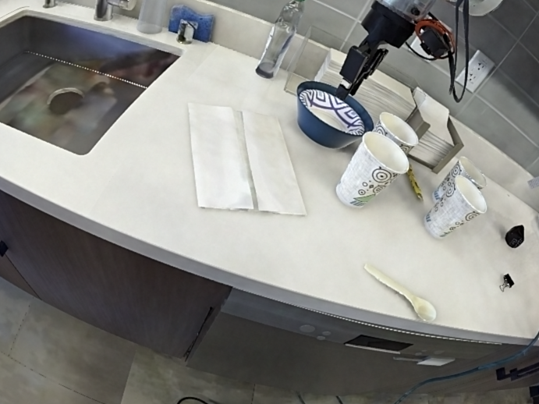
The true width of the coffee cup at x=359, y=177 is 7.1 centimetres.
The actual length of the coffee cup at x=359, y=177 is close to 13.2 centimetres.
